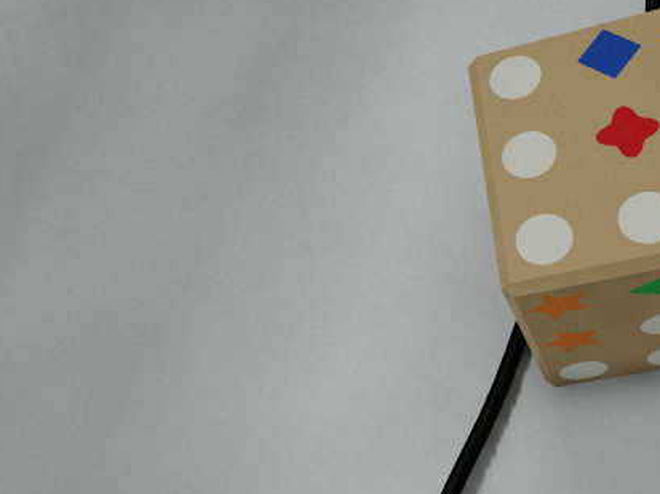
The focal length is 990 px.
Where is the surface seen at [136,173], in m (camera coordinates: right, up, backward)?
(-0.060, 0.023, -0.309)

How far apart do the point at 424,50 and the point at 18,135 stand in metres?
0.141

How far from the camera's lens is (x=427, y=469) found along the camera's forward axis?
23.6 cm

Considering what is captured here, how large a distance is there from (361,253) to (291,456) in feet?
0.188

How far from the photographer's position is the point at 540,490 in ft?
0.736

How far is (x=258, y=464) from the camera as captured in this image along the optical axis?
0.251m

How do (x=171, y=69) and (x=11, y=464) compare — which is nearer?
(x=11, y=464)

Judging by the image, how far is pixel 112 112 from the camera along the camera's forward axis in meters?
0.324

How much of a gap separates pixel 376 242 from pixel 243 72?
0.080 m

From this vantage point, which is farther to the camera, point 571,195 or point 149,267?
point 149,267

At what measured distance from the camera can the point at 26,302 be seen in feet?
0.988

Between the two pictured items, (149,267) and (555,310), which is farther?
(149,267)

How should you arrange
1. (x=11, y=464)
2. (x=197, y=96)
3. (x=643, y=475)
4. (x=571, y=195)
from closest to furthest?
(x=571, y=195)
(x=643, y=475)
(x=11, y=464)
(x=197, y=96)

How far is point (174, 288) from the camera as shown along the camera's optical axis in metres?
0.284

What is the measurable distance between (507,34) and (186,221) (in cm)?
10.8

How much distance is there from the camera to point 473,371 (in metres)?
0.242

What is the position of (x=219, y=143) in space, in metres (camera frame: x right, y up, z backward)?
(-0.034, 0.032, -0.303)

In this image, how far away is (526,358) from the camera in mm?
239

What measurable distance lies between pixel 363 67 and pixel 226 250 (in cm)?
6.9

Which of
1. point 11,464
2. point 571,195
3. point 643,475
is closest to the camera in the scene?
point 571,195

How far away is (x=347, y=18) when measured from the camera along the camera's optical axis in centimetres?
30.8

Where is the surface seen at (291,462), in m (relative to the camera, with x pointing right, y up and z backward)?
(-0.010, -0.054, -0.248)
